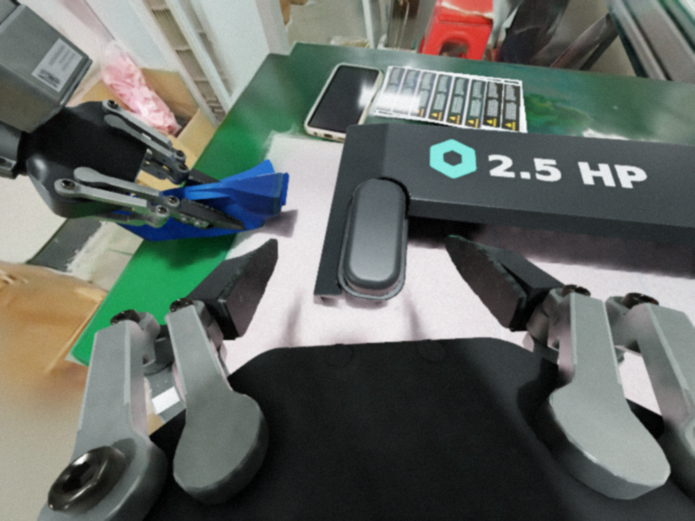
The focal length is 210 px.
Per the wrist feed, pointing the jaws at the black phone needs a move up.
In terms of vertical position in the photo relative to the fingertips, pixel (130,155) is further up.
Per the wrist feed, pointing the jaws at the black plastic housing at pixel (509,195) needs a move up.
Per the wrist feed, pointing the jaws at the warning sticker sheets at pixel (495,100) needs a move up.
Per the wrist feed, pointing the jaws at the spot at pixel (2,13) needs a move up.
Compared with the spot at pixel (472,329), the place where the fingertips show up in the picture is higher.
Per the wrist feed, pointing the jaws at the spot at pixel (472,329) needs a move down.
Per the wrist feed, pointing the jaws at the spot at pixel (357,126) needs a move up.
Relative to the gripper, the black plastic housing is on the right.
